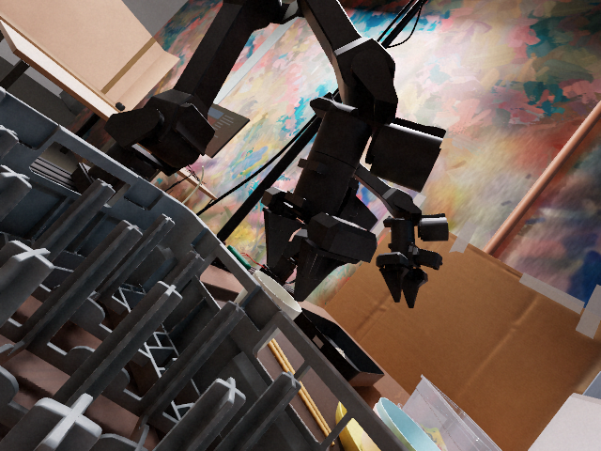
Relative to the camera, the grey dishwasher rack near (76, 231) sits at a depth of 18 centimetres.
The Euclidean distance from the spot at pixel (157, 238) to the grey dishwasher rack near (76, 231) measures 5 centimetres.
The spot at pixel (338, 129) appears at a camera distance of 29 centimetres.
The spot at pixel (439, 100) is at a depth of 156 centimetres.
